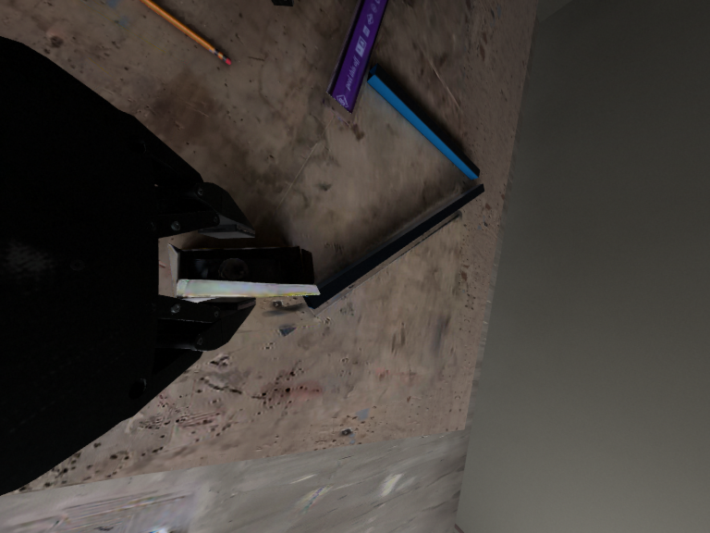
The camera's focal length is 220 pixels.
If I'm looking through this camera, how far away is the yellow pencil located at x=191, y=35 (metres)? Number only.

0.277

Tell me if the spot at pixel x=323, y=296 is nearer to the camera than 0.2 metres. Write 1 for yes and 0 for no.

0

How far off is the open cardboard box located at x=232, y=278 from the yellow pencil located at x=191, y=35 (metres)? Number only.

0.317

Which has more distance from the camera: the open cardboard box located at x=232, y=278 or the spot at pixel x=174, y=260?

open cardboard box located at x=232, y=278

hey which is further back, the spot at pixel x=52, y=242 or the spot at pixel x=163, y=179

spot at pixel x=163, y=179

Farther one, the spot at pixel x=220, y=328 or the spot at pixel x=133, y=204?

spot at pixel x=220, y=328

